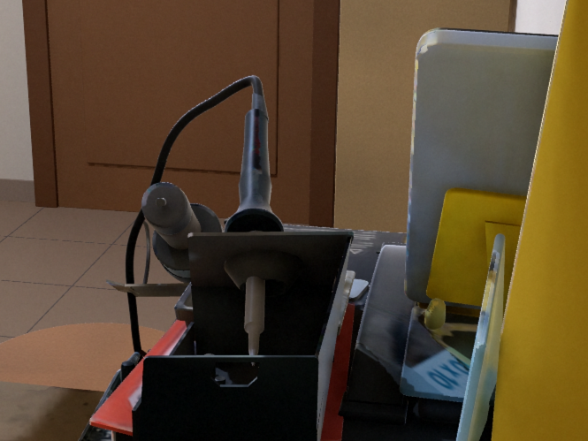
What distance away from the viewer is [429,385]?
16.88 inches

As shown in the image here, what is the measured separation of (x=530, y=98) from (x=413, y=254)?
0.373ft

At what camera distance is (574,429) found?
353 millimetres

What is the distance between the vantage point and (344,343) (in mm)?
497

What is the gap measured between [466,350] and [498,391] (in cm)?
10.8

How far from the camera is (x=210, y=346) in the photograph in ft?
1.56

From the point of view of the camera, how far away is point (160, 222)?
1.929 feet

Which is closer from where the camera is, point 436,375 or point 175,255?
point 436,375

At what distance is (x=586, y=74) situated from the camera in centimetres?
30.7

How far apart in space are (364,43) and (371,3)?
0.07 m

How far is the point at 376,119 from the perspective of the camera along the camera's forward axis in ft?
6.57

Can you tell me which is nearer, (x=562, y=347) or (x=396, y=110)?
(x=562, y=347)

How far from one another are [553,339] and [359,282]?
0.23 meters

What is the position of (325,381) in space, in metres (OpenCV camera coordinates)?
(0.013, 0.065, 0.431)

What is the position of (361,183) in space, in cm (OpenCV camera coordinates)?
(13.0, -7.2, 204.7)

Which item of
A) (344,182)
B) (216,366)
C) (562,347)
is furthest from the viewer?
(344,182)

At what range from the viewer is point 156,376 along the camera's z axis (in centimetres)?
37.9

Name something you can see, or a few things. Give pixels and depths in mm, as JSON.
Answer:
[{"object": "dark flexible cord", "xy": [257, 86], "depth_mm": 548}, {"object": "black soldering iron stand", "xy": [309, 305], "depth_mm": 475}, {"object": "narrow pale blue-grey strip", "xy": [491, 305], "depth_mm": 357}]
